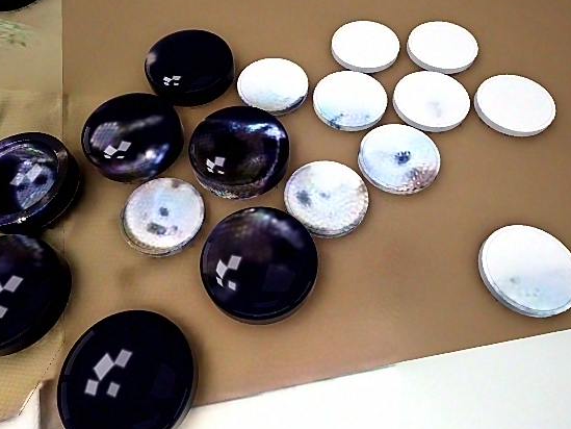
**Question:** If you measured straight from the white disc at <180, 218> to the spot at <406, 344> with a ruler, what would you get?
**Answer:** About 5.5 inches

**Question:** If you measured straight from the spot at <198, 343> to the spot at <193, 381> with a ruler, what would you get?
**Answer:** About 0.8 inches

**Question:** If you measured straight from the spot at <482, 360> to the spot at <374, 209> with a ruler, what would you get?
**Answer:** About 3.7 inches

**Question:** If you measured straight from the spot at <344, 57> to the spot at <66, 277> with a ruler, what would you get?
**Answer:** About 9.1 inches

**Question:** Is the spot at <193, 381> or the white disc at <180, 218> the nearer one?
**Answer:** The spot at <193, 381>

**Question:** i need the depth for the spot at <66, 277>
**Answer:** About 8.1 inches

